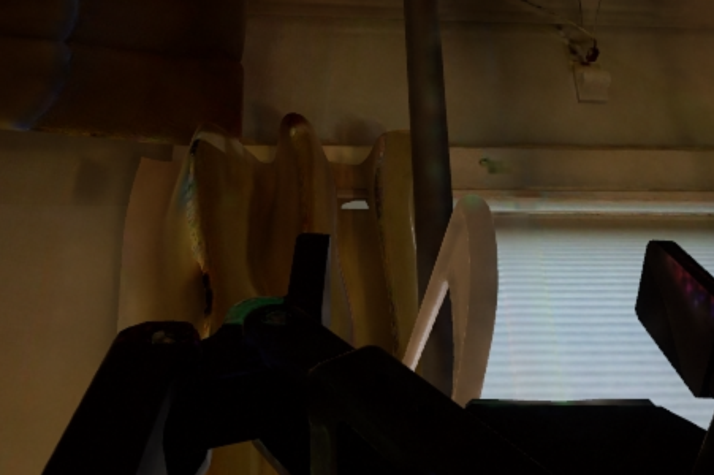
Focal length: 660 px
Straight-line range from the fingertips to pixel [415, 21]: 313mm.
Distance from the fingertips to pixel [432, 24]: 311mm.
Pixel [436, 350] lies ahead of the gripper tips, along the gripper axis, by 131mm.
